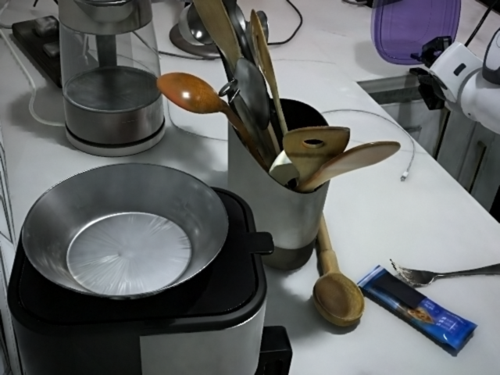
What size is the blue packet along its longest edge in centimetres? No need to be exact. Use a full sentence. The maximum extent of the blue packet is roughly 13 cm.
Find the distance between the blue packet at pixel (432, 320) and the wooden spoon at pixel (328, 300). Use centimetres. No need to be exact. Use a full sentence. Going straight from the blue packet at pixel (432, 320) to the wooden spoon at pixel (328, 300) covers 12 cm.
